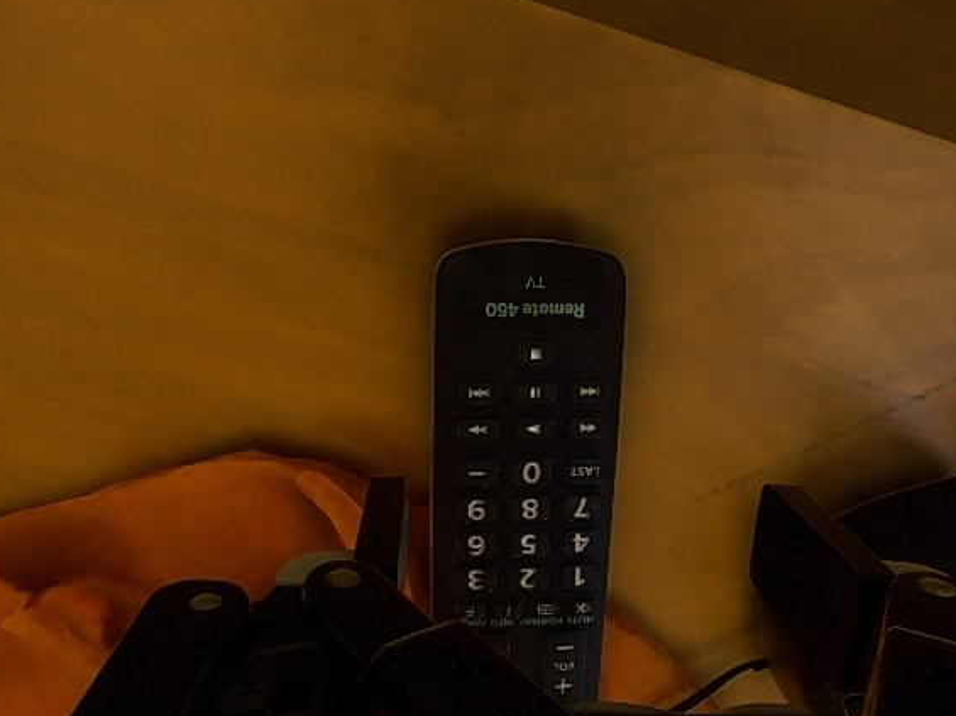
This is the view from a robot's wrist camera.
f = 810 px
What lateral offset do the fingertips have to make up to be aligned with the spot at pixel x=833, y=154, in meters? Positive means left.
-0.073
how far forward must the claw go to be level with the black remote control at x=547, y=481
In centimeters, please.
4.5
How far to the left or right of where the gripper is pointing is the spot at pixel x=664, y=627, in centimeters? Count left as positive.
-5.0
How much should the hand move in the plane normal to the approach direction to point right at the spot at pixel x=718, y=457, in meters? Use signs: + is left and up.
[-0.058, -0.019]
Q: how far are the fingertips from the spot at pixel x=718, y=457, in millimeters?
95
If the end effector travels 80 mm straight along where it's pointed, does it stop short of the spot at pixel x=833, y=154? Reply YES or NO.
NO
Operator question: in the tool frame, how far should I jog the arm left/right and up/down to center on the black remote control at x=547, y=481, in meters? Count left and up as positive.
[-0.002, -0.014]
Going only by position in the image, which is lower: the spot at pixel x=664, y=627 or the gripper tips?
the spot at pixel x=664, y=627
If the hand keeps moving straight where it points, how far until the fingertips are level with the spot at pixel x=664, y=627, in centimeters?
8.6
